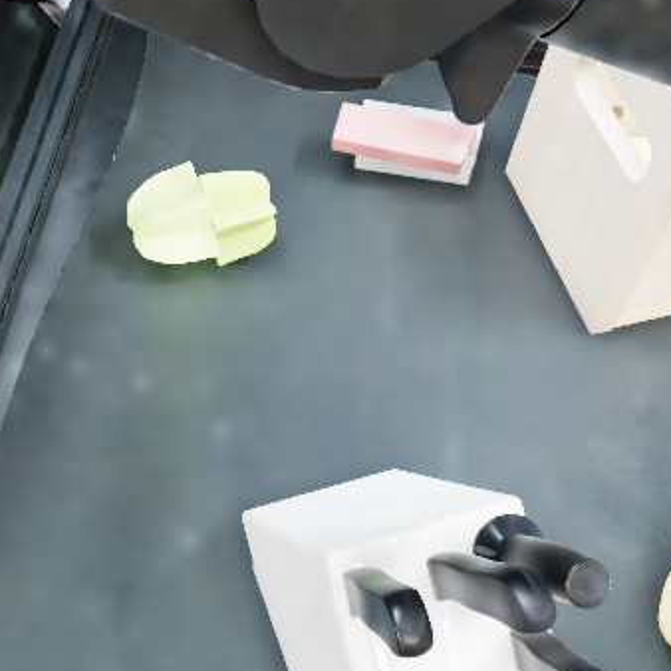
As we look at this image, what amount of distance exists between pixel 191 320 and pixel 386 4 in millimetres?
393

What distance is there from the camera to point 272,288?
55.8cm

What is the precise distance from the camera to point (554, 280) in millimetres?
577

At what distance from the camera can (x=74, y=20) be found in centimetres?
63.5

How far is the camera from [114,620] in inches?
17.62

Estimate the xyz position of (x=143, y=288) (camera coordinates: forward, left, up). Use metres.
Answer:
(0.550, 0.098, 0.023)

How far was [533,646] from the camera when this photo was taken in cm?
32.3

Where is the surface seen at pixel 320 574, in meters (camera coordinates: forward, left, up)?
(0.339, 0.005, -0.077)

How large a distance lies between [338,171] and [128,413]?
7.59 inches

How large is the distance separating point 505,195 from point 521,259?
0.046 m

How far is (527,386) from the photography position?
0.536 m

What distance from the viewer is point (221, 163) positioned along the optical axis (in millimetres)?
605

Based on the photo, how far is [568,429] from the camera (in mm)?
523

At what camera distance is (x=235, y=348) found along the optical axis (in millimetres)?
534

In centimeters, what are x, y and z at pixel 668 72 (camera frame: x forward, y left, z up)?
(20.0, -6.1, 4.8)
